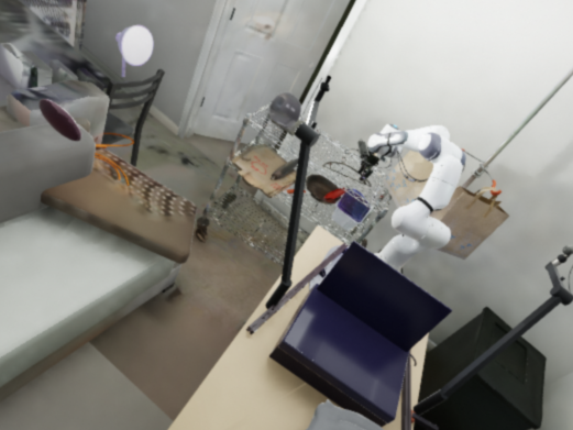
distance camera the wire rack at (201,231)
Approximately 2.60 m.
Of the spot at (242,254) and the flattened brown packaging at (260,161), which one is farther from the camera?
The spot at (242,254).
How far is the spot at (99,220) from where the picture was taken?
The depth is 1.72 m.
